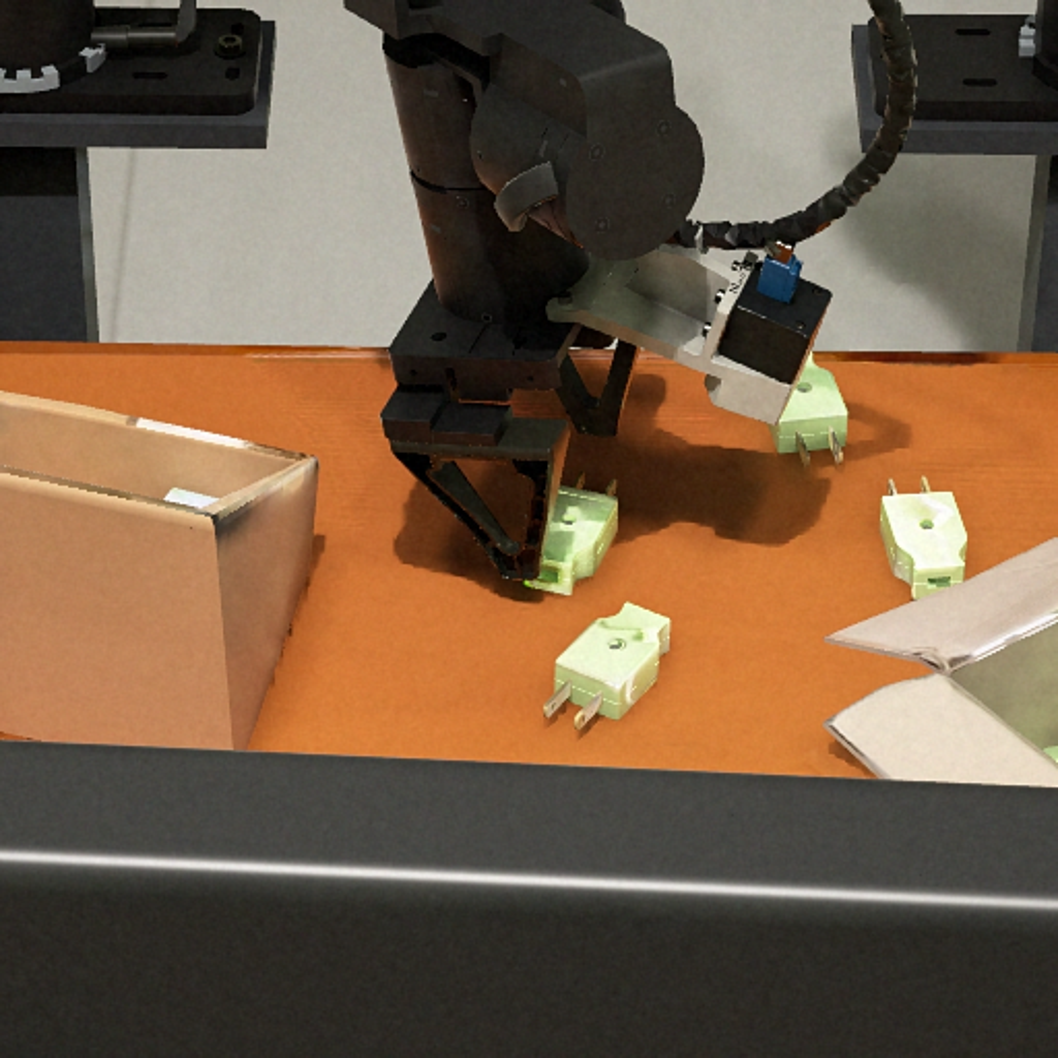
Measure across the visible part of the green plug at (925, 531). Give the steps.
True size ≈ 3.0 cm
Endpoints: (884, 546), (960, 520)
Size in pixels = √((960 − 884)² + (546 − 520)²) = 80 px
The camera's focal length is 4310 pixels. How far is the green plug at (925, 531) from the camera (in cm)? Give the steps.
Distance = focal length × true size / size in pixels = 4310 × 3.0 / 80 = 161.6 cm
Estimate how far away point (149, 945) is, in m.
0.659
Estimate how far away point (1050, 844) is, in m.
0.657
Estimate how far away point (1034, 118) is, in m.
1.810
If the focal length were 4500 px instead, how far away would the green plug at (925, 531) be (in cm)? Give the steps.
Distance = focal length × true size / size in pixels = 4500 × 3.0 / 80 = 168.8 cm
